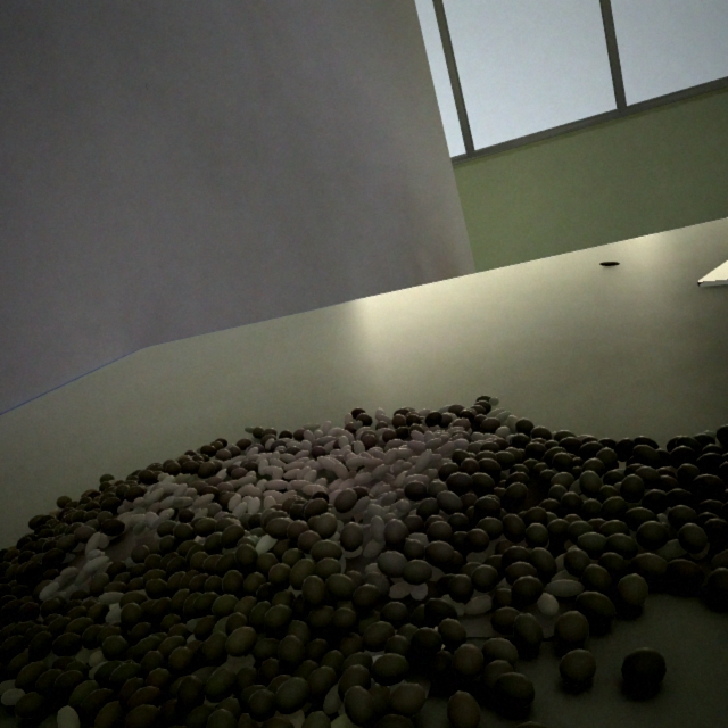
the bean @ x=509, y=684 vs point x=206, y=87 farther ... point x=206, y=87
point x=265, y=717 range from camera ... 80 mm
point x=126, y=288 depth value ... 541 mm
